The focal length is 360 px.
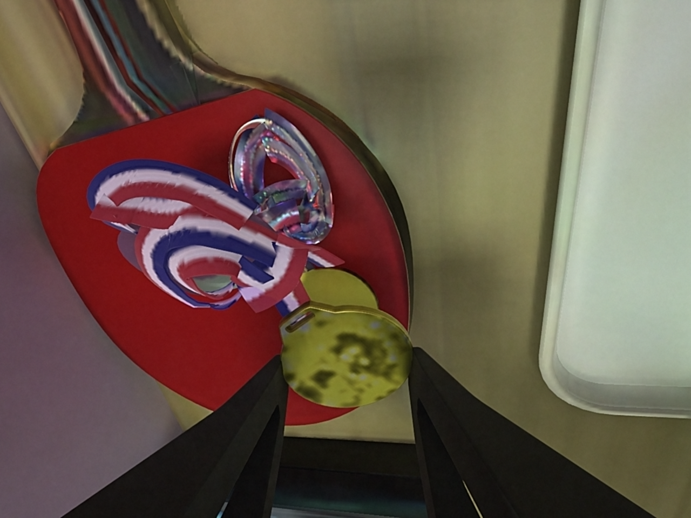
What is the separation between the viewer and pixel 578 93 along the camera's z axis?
101 millimetres

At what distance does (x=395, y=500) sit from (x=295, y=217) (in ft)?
0.519

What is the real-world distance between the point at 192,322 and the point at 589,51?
0.600ft

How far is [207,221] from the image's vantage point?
0.247 ft

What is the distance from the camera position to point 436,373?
0.086 meters

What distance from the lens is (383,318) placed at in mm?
97

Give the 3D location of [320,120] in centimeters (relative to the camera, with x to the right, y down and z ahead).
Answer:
(-0.9, -4.8, 12.2)

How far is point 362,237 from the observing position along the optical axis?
0.448 ft

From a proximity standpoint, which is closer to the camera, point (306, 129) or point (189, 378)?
point (306, 129)

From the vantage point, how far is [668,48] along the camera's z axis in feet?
0.333

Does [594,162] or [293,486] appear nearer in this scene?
[594,162]

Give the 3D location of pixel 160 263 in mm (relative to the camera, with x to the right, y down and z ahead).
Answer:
(-40, 1, 78)

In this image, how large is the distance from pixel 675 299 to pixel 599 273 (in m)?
0.030

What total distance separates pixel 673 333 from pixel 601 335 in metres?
0.025

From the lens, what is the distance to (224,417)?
72mm

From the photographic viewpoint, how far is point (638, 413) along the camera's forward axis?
0.148 meters

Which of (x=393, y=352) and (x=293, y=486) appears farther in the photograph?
(x=293, y=486)
